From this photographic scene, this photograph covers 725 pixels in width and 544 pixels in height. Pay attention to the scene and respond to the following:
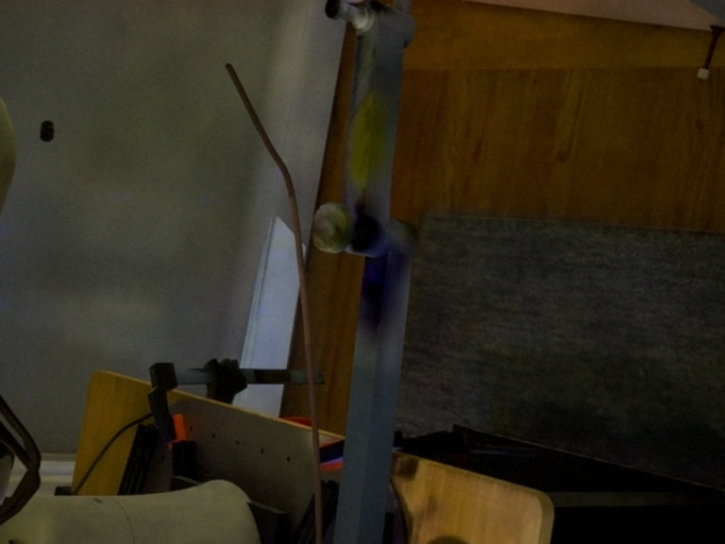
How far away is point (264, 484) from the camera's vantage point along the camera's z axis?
1.220 metres

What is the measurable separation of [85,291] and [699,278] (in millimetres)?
1007

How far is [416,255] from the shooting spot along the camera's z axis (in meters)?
2.187

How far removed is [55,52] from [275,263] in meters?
0.610

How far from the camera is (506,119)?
6.862 ft

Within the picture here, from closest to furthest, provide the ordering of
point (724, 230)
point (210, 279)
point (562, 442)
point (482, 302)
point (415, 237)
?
point (415, 237) → point (724, 230) → point (562, 442) → point (482, 302) → point (210, 279)

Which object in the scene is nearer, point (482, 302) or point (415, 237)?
point (415, 237)

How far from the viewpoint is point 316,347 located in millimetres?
2345

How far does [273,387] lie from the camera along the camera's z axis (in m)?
2.371

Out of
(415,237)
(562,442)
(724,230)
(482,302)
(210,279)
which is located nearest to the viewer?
(415,237)

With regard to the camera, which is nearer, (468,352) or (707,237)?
(707,237)

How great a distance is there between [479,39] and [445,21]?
0.316 feet

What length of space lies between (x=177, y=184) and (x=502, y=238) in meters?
0.590

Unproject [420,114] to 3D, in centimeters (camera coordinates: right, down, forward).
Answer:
(10.8, -29.2, 223.4)

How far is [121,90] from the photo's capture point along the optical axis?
205.5 centimetres

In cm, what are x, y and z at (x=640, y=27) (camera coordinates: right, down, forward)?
(44.5, -39.1, 192.6)

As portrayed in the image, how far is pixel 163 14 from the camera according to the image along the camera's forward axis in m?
2.099

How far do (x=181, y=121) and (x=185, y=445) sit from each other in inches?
38.67

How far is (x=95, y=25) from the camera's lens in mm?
2006

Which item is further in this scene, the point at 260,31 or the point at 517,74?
the point at 260,31

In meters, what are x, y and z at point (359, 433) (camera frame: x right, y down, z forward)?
(-0.002, 0.097, 0.723)

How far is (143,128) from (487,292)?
66.1 centimetres

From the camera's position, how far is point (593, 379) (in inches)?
74.58
